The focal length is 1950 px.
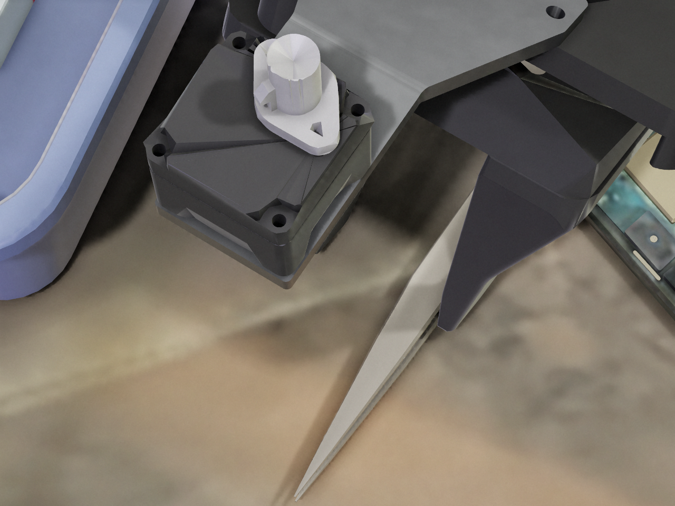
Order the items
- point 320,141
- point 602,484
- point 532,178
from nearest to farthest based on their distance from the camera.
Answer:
point 320,141 → point 532,178 → point 602,484

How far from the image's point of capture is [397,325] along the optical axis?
41.6cm

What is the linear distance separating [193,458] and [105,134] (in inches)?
2.82

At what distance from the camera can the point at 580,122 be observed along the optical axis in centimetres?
34.2

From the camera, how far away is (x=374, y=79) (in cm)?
30.9

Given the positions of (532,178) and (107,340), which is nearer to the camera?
(532,178)

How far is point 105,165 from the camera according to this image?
0.43 metres

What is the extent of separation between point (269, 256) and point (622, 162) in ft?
0.30

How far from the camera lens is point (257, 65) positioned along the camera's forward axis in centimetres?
28.5

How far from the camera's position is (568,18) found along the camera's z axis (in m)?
0.33

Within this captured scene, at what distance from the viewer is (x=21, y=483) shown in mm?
415

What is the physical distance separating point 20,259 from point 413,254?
8.7 cm

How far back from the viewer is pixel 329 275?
0.43 metres

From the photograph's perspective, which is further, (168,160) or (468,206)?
(468,206)

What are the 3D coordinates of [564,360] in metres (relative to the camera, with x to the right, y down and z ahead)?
(0.049, 0.023, 0.421)

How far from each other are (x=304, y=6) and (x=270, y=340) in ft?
0.41

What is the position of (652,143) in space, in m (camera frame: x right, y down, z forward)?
(0.070, -0.024, 0.432)
